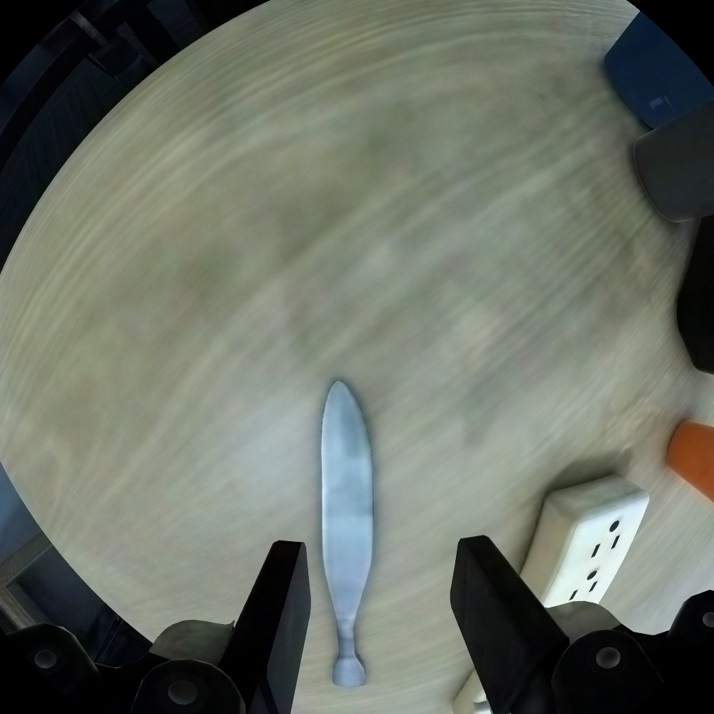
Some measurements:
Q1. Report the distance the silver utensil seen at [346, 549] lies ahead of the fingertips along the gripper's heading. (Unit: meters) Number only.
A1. 0.046

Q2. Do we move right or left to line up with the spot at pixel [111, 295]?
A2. left

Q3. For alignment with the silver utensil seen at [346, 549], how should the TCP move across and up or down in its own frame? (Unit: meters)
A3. left 0.010, then down 0.024

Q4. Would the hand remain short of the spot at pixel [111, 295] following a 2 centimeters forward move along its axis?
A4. yes

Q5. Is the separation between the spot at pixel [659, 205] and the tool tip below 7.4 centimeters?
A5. no

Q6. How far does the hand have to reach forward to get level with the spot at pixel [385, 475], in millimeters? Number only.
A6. 44

